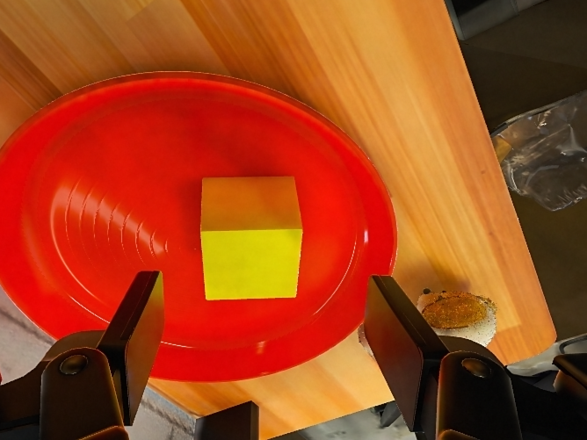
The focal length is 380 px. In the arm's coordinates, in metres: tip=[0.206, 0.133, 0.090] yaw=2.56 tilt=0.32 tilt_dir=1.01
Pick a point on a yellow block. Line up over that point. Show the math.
Yellow block: pixel (265, 263)
Where the gripper would land: (260, 233)
Error right in the image ≈ 0.002 m
Error up in the image ≈ -0.016 m
Image right, in the arm's axes = (cos(yaw), sin(yaw)) = (cos(2.56), sin(2.56)) = (-0.836, 0.549)
Image up, in the arm's axes = (-sin(yaw), cos(yaw)) = (-0.549, -0.836)
Move = error right × image right + error up × image up = 0.002 × (-0.836, 0.549) + (-0.016) × (-0.549, -0.836) = (0.007, 0.014) m
Target = tip + move = (0.206, 0.133) + (0.007, 0.014) = (0.213, 0.147) m
Length of the move = √(0.007² + 0.014²) = 0.016 m
Lined up before the move (within 0.02 m)? 0.016 < 0.02, so yes
